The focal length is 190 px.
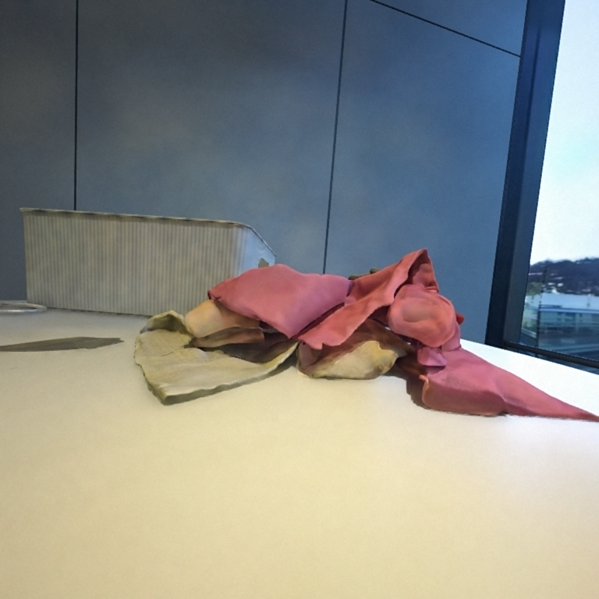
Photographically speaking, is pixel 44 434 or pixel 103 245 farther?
pixel 103 245

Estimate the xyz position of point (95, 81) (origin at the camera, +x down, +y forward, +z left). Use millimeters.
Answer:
(-799, 707, 748)

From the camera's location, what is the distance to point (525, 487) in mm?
67

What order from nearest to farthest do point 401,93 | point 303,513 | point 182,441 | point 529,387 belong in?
point 303,513 → point 182,441 → point 529,387 → point 401,93

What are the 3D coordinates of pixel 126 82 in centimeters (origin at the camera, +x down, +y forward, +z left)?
(-81.5, 72.4, 64.9)

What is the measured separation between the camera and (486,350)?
0.263 m

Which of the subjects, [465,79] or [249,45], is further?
[465,79]

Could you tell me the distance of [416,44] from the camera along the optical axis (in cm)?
91.3

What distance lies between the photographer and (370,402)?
11.4cm

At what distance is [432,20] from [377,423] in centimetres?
172.2

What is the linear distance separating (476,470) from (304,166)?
40.43 inches

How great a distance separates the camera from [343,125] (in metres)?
0.878

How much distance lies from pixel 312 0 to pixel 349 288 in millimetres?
1390

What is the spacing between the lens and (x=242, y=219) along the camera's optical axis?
0.829 meters

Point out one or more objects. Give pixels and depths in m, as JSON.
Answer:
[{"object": "peach cloth", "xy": [210, 322], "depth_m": 0.155}]

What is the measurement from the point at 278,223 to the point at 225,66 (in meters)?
0.641

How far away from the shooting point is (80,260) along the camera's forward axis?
1.012ft

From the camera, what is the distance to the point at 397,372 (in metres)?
0.162
